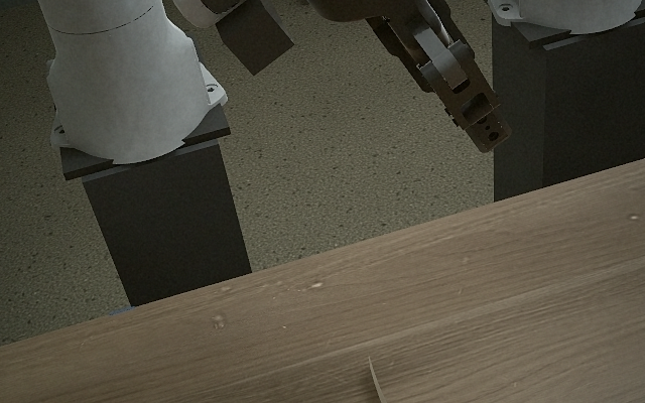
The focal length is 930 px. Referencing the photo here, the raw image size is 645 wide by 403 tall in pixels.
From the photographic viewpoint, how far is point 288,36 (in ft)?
1.443

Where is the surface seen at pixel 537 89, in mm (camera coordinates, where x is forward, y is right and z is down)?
(1036, 240, -125)

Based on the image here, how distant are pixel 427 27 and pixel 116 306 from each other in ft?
5.655

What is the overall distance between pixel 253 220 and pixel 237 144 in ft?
1.027

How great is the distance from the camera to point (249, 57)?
43.9cm

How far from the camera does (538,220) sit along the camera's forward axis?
2.591 feet

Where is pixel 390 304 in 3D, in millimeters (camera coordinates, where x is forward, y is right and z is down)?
(740, 54, 82)

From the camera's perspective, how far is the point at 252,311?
754 mm

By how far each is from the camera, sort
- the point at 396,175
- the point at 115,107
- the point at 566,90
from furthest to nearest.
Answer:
1. the point at 396,175
2. the point at 566,90
3. the point at 115,107

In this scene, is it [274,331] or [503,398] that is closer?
[503,398]

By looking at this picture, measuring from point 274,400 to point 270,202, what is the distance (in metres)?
1.601

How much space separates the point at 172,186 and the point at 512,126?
0.441m

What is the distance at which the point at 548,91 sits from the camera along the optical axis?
40.09 inches

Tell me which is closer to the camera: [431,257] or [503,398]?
[503,398]

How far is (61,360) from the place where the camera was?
0.742 metres

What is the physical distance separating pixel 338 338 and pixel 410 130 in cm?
173.4

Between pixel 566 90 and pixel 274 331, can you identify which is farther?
pixel 566 90

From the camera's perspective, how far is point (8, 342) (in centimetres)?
203.7

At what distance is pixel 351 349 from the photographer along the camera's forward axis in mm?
711

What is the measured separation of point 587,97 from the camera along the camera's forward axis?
104.0 cm

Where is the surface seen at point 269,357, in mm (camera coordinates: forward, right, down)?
(716, -41, 120)

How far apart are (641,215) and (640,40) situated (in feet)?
1.016

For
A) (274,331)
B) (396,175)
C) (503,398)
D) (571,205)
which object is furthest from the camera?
(396,175)
